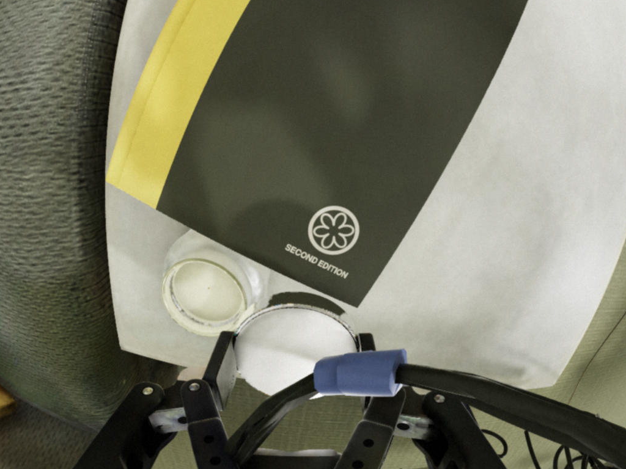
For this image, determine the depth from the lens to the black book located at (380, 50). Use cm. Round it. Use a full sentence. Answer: The black book located at (380, 50) has a depth from the camera of 13 cm.
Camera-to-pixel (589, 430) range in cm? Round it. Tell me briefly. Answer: The camera is separated from pixel (589, 430) by 3 cm.
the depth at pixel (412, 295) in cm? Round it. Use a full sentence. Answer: As far as I can tell, pixel (412, 295) is 27 cm from the camera.
